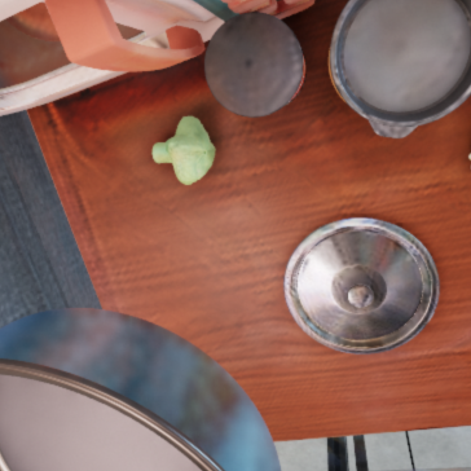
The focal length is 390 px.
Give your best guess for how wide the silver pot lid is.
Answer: Approximately 99 millimetres.
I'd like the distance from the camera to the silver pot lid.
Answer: It's 253 millimetres away.
